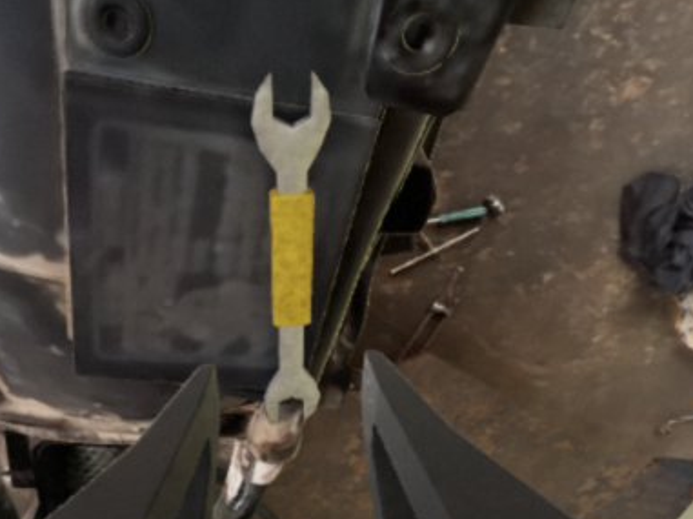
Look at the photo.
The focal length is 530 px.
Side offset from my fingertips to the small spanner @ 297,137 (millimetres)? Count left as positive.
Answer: -2
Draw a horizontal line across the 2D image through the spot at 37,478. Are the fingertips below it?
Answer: no
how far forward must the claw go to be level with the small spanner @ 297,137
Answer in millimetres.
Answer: 52
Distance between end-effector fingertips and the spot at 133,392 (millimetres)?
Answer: 157
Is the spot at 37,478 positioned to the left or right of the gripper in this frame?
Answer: left
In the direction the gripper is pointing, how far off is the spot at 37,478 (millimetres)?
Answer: 185
